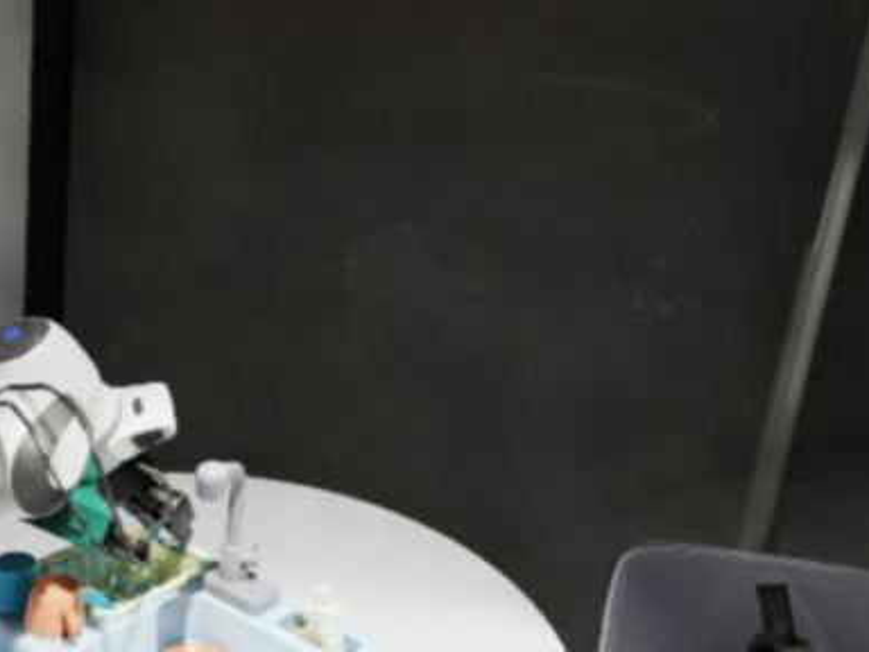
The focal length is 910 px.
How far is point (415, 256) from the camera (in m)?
1.732
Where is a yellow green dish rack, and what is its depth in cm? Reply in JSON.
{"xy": [170, 569], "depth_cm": 109.0}
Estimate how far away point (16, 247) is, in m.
1.799
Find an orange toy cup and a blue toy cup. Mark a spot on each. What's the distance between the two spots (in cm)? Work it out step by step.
Orange toy cup: at (53, 601), depth ≈ 89.5 cm
Blue toy cup: at (16, 585), depth ≈ 93.2 cm
Difference in the image plane ≈ 4.8 cm
Depth difference = 93.2 − 89.5 = 3.7 cm
Straight-line distance = √(difference in the image plane² + depth difference²) = √(4.8² + 3.7²) = 6.1 cm
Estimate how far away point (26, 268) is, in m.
1.836
